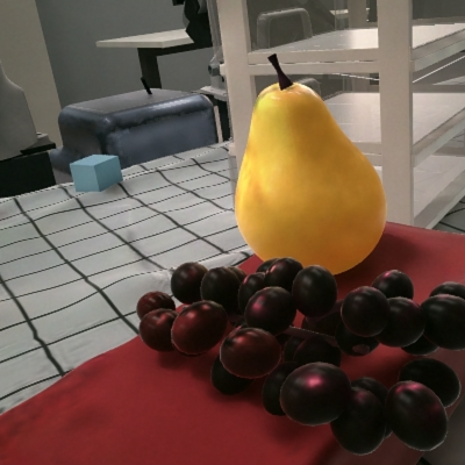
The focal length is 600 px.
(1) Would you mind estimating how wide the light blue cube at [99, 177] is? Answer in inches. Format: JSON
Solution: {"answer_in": 1.9}
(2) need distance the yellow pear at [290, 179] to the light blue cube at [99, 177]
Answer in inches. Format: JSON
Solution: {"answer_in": 15.5}
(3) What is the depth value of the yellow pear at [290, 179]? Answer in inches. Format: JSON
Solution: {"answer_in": 10.3}
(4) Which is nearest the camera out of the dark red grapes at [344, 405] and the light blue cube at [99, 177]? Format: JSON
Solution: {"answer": "dark red grapes"}
